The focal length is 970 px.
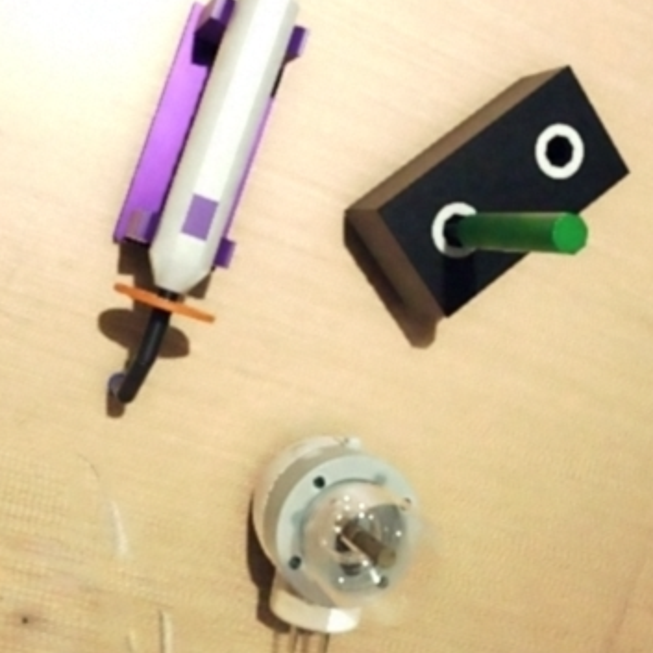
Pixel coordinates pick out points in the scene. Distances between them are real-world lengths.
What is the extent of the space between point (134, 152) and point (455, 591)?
228 mm

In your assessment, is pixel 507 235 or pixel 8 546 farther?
pixel 8 546

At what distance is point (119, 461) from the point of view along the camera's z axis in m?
0.370

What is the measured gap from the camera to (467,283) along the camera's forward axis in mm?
364

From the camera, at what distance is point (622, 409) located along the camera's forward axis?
1.435 ft

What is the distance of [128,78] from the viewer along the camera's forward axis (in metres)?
0.355

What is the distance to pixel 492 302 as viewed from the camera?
1.350ft

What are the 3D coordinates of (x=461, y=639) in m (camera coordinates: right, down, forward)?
(0.059, 0.136, 0.424)

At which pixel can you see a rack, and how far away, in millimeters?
(529, 135), 366 millimeters

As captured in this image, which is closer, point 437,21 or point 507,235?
point 507,235

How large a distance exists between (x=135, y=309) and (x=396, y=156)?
0.397ft

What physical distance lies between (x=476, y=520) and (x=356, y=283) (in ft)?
0.386

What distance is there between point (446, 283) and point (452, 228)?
0.82 inches

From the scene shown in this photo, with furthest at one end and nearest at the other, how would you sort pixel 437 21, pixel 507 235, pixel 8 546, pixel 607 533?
1. pixel 607 533
2. pixel 437 21
3. pixel 8 546
4. pixel 507 235

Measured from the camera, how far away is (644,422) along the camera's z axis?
0.442 metres

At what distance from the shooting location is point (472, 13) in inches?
15.53

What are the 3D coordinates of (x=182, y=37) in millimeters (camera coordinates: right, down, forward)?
(-53, -106, 354)

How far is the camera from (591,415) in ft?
1.419
